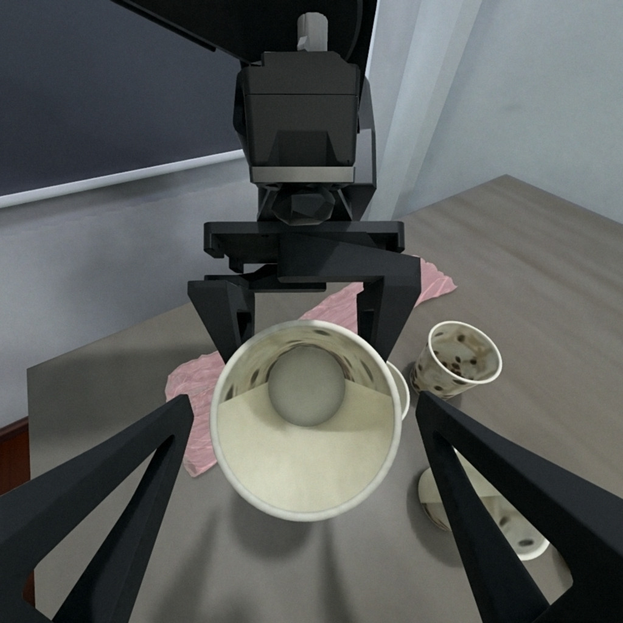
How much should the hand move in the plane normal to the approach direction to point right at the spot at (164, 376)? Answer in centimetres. To center the spot at (164, 376) on the tool axis, the gripper moves 18.9 cm left and 14.7 cm down.
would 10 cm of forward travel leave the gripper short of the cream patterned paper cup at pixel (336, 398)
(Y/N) N
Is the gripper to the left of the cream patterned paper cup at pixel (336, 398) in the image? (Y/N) Y
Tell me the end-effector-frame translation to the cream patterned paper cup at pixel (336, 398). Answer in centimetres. Move 2.2 cm right, 5.9 cm down and 6.0 cm forward.
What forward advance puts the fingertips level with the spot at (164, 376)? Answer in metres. About 0.189 m along the axis.
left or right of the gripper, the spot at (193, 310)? Left, that's it.
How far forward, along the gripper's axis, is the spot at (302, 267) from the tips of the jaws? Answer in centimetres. Roughly 4.2 cm ahead of the tips.
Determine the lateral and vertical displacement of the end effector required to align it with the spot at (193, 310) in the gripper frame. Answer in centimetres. To line the gripper up with the spot at (193, 310) in its own frame, it should move 18.2 cm left and 10.0 cm down.
